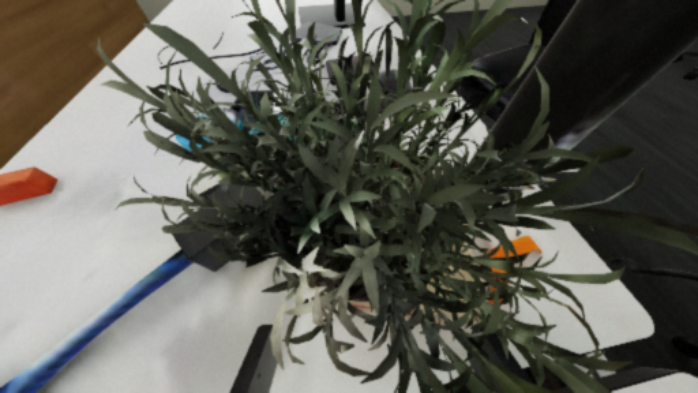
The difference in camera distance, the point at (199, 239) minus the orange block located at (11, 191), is -6.6 cm.
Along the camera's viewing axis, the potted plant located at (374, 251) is 4.9 cm out.
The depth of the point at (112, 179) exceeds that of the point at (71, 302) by 8.9 cm.
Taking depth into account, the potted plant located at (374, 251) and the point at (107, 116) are 58.1 cm apart.
